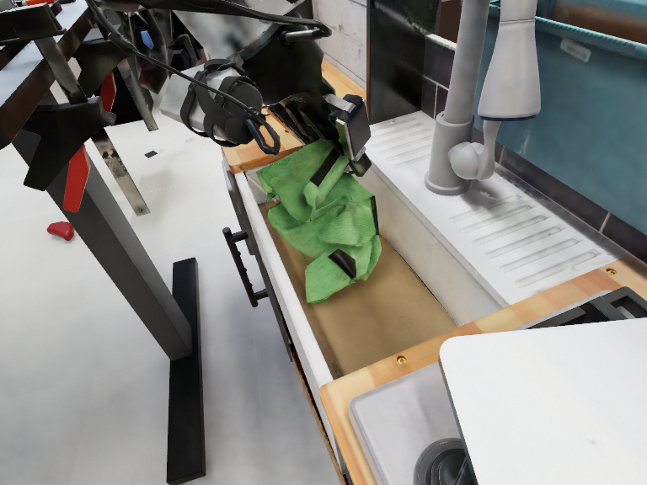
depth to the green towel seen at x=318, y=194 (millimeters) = 383
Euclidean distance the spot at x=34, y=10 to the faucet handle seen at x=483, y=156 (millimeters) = 436
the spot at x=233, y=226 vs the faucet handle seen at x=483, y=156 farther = spot at x=233, y=226
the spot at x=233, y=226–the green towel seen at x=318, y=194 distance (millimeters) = 986
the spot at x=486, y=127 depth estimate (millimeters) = 320
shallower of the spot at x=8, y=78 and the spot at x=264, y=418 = spot at x=8, y=78
